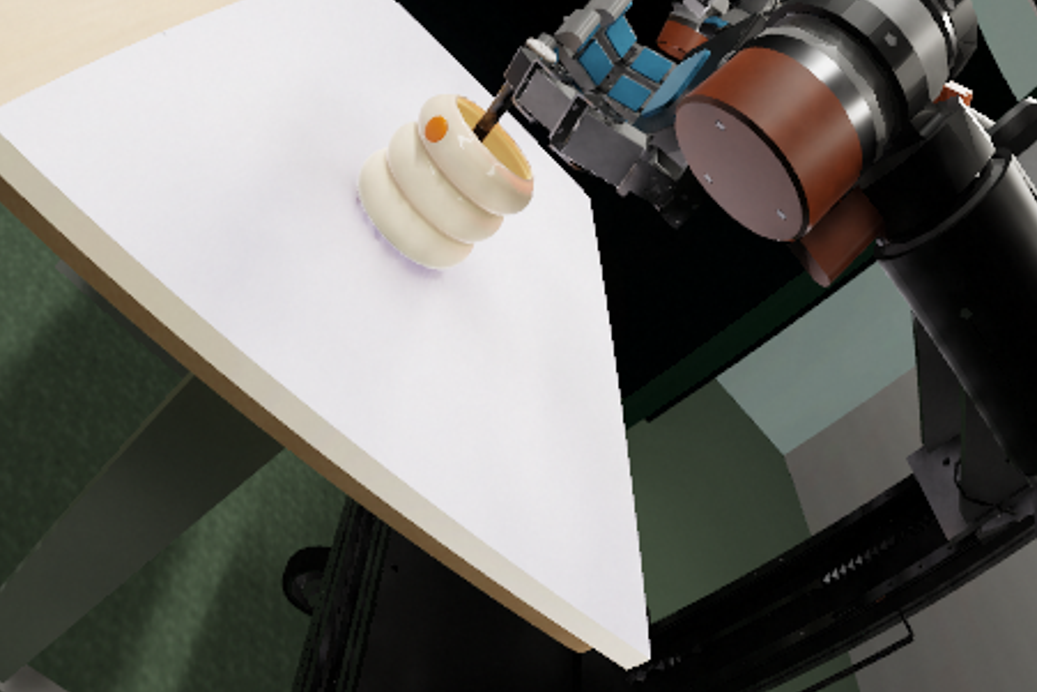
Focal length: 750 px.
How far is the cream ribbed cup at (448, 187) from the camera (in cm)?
53.3
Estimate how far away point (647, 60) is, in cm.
55.8
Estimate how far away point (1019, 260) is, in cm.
23.5
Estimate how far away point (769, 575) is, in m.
0.88
